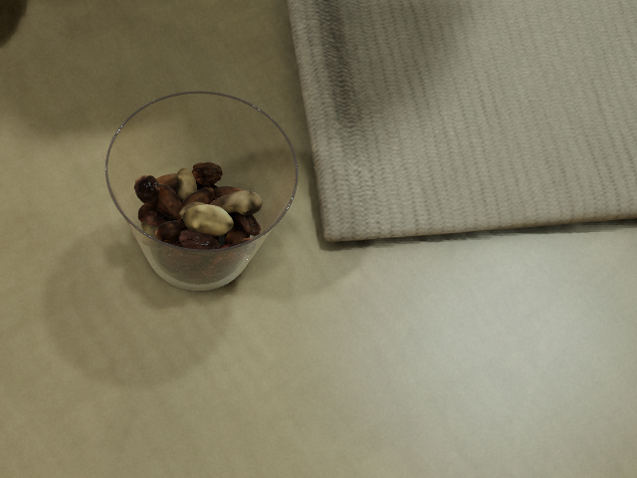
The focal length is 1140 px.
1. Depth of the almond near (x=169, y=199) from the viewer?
551 millimetres
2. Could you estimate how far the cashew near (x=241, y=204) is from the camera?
554 millimetres
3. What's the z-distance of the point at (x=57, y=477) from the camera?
509 millimetres
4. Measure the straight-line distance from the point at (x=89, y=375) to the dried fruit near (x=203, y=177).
111 millimetres
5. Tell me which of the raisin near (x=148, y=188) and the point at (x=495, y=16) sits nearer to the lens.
The raisin near (x=148, y=188)
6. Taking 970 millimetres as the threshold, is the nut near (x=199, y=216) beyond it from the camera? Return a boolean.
False
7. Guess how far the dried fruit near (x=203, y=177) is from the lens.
564 millimetres
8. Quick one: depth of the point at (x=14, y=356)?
536 millimetres
